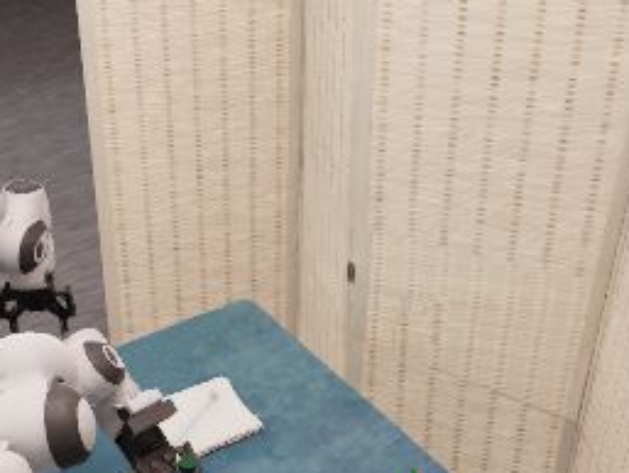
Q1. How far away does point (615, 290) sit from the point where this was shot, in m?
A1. about 2.4 m

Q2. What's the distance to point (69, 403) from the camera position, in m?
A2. about 1.4 m

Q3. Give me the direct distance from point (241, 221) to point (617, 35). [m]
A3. about 1.1 m

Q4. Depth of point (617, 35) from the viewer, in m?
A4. about 2.1 m

